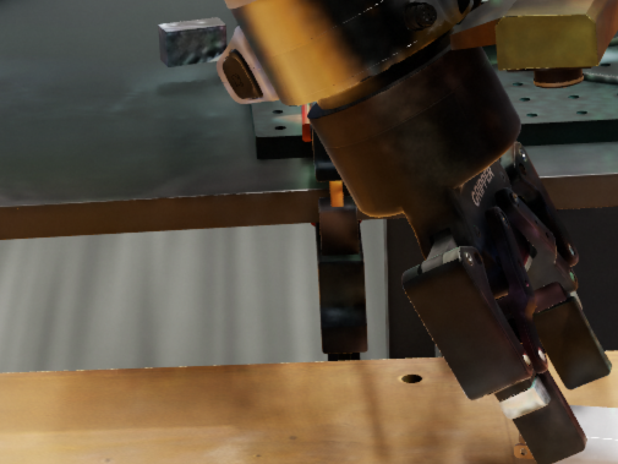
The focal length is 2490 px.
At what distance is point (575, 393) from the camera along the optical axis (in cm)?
114.5

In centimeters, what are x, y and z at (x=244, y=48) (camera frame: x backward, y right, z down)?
(-101.0, -2.6, -7.4)

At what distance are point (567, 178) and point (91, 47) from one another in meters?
0.344

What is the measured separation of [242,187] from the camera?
1.204 metres

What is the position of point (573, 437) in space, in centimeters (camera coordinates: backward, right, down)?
(-100.2, 10.7, 8.3)

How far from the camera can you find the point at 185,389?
116.3 centimetres

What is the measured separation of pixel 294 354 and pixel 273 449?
6.355 ft

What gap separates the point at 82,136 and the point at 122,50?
148mm

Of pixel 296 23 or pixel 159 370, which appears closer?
pixel 296 23

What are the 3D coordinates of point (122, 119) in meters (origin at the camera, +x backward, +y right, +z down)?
(-1.306, -0.097, -0.059)

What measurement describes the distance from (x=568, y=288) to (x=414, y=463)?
0.337 ft

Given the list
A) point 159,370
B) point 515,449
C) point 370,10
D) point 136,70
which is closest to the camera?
point 370,10

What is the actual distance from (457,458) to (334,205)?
157 millimetres

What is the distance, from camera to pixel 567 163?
1221 millimetres

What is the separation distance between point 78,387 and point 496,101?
0.282 meters

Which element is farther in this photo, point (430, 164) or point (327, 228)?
point (327, 228)

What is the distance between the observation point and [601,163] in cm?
122.0

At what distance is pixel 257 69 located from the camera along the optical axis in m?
1.010

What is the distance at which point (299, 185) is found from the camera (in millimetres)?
1204

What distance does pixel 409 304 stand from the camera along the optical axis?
2.152 metres

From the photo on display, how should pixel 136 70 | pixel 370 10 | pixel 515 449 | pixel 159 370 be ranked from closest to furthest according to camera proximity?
pixel 370 10, pixel 515 449, pixel 159 370, pixel 136 70

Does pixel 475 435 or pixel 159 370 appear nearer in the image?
pixel 475 435

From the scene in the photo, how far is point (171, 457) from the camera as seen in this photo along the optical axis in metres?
1.098
